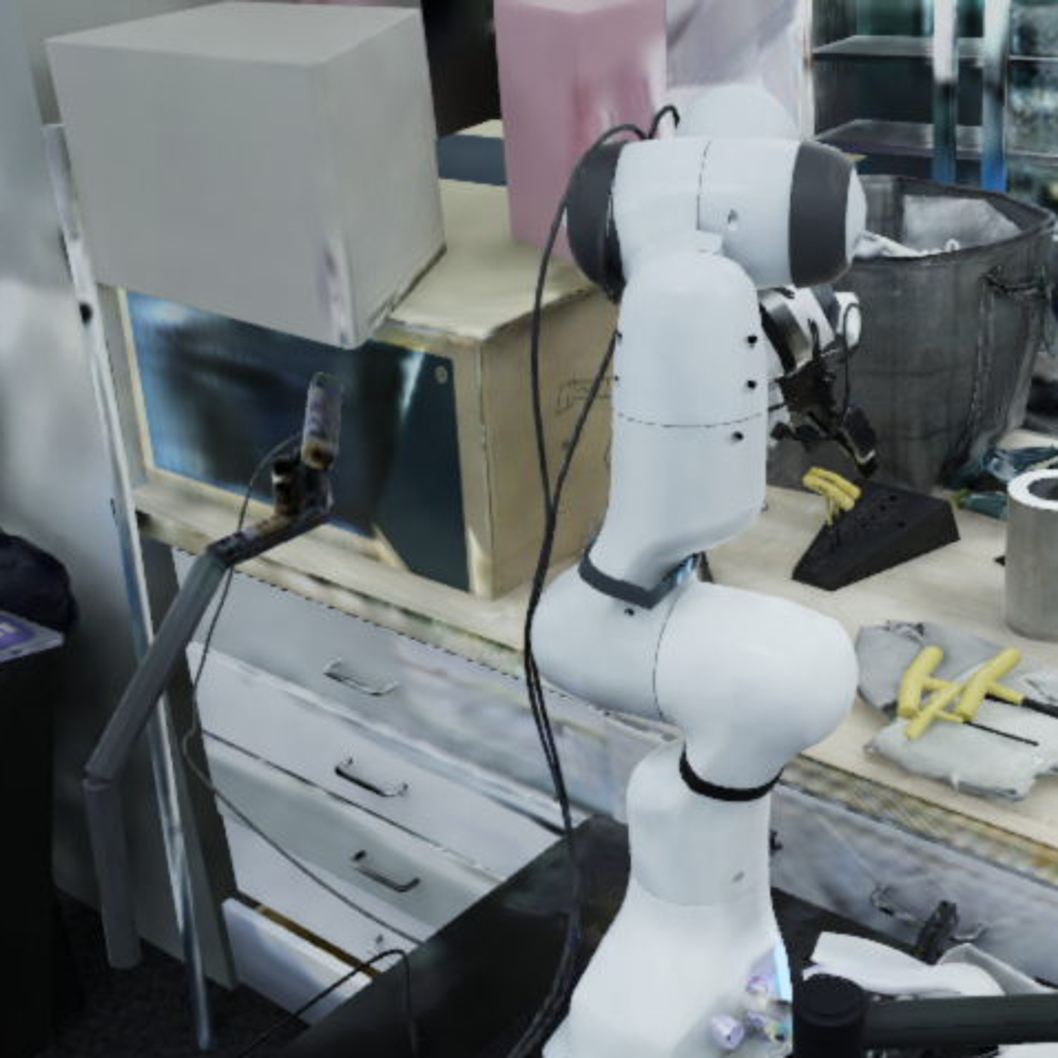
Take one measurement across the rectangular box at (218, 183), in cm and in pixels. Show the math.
Physical span ≈ 44.4 cm
Edges: (77, 199), (435, 159)
Span in the image = √((435 - 77)² + (199 - 159)²) = 360 px
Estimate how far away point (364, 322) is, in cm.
175.2
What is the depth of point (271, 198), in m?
1.737
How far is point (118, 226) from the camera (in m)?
1.977
